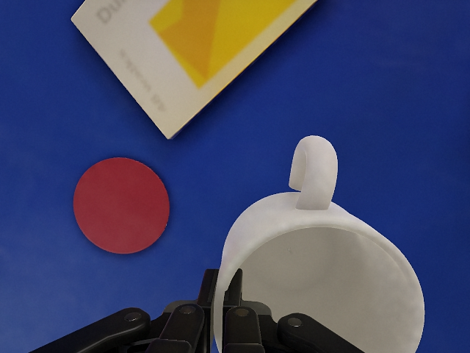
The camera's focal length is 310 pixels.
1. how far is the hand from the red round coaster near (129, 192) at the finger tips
around 0.161 metres
